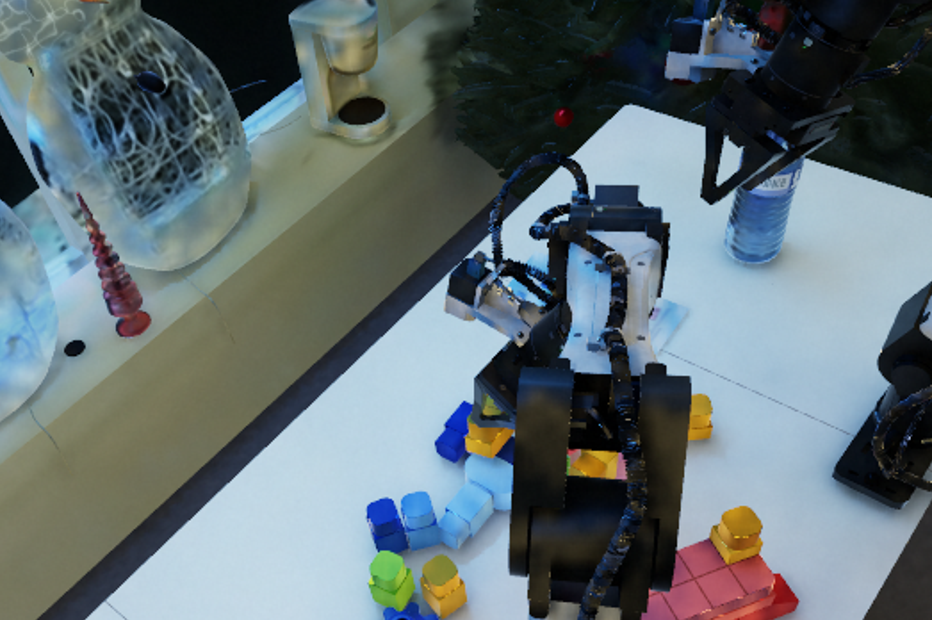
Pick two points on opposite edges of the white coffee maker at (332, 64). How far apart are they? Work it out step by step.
True span ≈ 17.2 cm
Endpoints: (299, 69), (377, 58)
Span in pixels = sqrt((377 - 299)^2 + (69 - 58)^2) = 79 px
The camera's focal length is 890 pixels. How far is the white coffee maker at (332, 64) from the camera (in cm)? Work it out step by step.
Distance = focal length * true span / span in pixels = 890 * 17.2 / 79 = 193.8 cm
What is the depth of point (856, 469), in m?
0.867
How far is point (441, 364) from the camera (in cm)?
104.1
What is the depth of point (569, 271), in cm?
62.9
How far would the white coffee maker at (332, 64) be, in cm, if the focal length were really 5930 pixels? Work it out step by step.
Distance = focal length * true span / span in pixels = 5930 * 17.2 / 79 = 1291.1 cm
